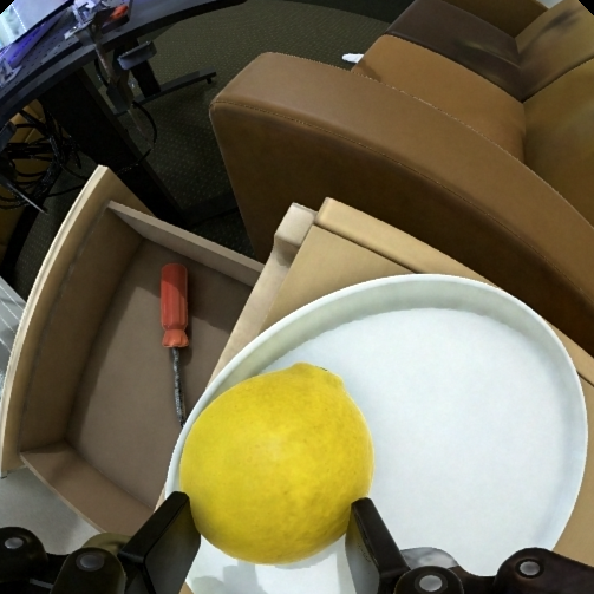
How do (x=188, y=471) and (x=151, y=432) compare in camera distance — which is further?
(x=151, y=432)

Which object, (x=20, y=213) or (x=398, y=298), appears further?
(x=20, y=213)

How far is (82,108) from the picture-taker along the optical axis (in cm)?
33.1

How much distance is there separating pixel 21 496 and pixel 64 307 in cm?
34.1

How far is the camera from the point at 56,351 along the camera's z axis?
24.8 centimetres

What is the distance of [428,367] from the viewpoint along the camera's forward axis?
0.133 metres

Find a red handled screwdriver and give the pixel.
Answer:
(174, 320)

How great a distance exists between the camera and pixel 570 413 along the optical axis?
0.392ft

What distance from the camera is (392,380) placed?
0.432ft

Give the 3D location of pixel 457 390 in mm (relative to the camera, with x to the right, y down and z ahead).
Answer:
(84, 47, 130)

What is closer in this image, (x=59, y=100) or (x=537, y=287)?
(x=537, y=287)

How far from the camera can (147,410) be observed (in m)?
0.299

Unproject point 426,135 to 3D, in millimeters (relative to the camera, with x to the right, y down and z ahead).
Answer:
(112, -142, 211)

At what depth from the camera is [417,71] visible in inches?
22.51

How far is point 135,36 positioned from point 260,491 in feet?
1.491

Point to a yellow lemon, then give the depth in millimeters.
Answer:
[272, 497], 60 millimeters

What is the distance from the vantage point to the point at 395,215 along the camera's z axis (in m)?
0.267

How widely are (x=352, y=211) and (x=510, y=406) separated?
5.69 inches

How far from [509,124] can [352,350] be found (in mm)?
853
